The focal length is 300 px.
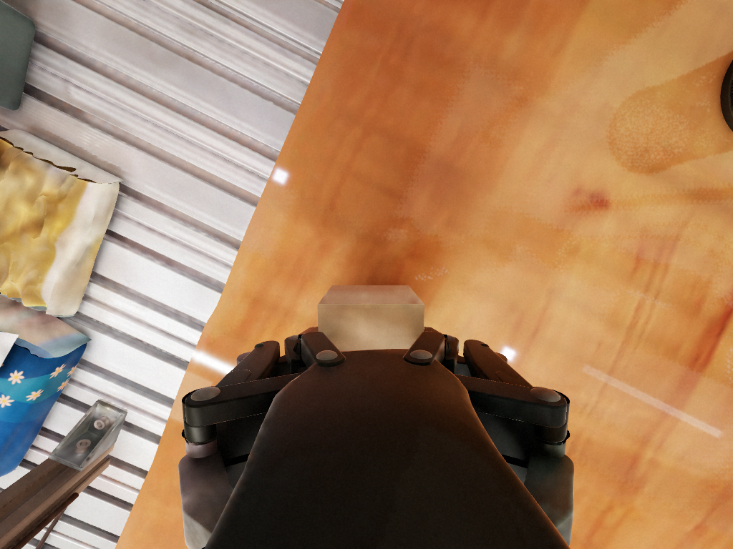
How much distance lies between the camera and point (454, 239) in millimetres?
250

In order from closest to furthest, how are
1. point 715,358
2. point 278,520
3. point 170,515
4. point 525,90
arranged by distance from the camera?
point 278,520 → point 525,90 → point 715,358 → point 170,515

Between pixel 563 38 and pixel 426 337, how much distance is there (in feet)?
0.857

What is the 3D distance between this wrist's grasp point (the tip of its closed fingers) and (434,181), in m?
0.135

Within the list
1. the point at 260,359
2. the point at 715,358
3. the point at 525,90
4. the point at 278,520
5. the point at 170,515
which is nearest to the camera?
the point at 278,520

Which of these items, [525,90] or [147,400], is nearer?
[525,90]

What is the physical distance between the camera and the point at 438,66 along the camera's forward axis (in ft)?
0.757

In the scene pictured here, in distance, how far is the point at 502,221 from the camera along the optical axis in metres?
0.248

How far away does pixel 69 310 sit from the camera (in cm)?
25.3

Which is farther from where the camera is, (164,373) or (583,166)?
(164,373)

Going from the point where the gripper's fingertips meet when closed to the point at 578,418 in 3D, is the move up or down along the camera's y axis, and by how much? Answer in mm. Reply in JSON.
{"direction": "down", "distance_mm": 89}

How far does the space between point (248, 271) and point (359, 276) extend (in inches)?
3.74

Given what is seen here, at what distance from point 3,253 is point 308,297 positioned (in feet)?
0.751

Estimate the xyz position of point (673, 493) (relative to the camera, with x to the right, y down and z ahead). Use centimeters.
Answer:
(28.9, 20.7, 28.4)

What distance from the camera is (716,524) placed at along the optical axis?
11.36 inches

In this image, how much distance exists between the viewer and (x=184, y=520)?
6.8cm

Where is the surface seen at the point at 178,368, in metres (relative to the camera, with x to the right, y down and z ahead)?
(-0.169, 0.085, 0.270)

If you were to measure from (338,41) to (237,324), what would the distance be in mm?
242

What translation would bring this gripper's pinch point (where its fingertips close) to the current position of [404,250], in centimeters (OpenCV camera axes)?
(2.9, -6.2, 4.9)

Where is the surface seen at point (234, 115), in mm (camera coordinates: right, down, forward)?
(-104, -126, 238)

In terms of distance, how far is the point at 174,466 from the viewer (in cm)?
28.4

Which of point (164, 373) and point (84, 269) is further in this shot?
point (164, 373)

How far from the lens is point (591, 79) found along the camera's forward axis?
23.1 cm

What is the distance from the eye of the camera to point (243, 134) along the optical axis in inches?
9.91

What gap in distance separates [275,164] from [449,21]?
0.559ft

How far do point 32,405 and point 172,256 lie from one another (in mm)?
163

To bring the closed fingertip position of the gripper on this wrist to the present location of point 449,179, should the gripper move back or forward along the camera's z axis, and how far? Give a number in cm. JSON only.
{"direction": "forward", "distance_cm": 4.0}
